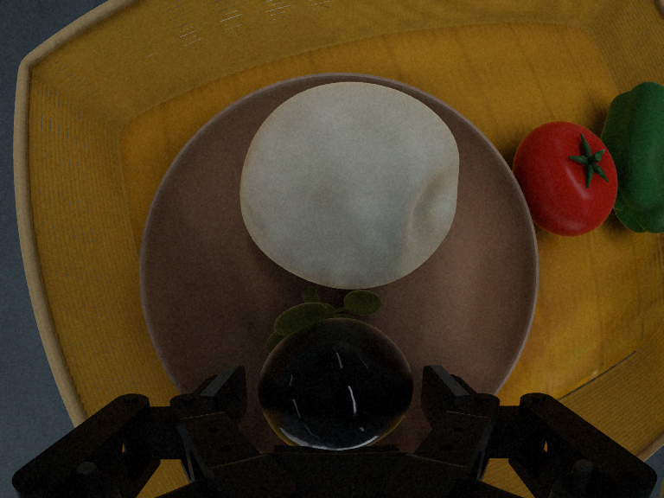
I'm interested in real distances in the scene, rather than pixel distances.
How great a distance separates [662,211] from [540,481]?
0.165 metres

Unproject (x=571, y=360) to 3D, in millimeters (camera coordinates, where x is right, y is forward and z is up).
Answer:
(155, 175, -72)

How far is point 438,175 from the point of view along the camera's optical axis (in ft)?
0.334

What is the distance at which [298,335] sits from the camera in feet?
0.411

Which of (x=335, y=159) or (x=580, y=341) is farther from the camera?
(x=580, y=341)

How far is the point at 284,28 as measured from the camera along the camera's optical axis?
161mm

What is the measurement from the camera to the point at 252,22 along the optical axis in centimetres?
15.3

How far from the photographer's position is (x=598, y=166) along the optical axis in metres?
0.121

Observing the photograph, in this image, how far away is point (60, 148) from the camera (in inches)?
5.50

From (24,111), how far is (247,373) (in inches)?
7.44

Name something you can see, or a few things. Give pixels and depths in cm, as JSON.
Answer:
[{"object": "glossy black round fruit", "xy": [336, 406], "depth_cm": 10.6}, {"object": "red tomato", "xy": [568, 169], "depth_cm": 12.6}]

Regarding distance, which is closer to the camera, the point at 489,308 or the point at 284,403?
the point at 284,403

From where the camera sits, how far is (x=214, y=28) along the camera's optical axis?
0.150 meters

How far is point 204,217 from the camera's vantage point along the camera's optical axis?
168mm

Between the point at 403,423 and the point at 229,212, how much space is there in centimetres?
14.4

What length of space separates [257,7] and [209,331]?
17.5 centimetres

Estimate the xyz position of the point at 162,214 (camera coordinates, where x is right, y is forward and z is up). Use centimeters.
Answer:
(-8.4, 15.4, 1.7)

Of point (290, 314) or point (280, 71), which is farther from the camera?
point (280, 71)
